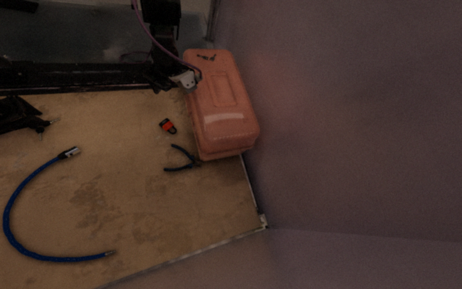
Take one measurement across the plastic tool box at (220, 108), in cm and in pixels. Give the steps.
Actual span ≈ 43.6 cm
Endpoints: (204, 48), (233, 155)
Span in pixels = √((233 − 204)² + (155 − 48)²) = 111 px
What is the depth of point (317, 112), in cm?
42.2
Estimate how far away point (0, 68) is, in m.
0.659
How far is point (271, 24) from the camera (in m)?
0.552
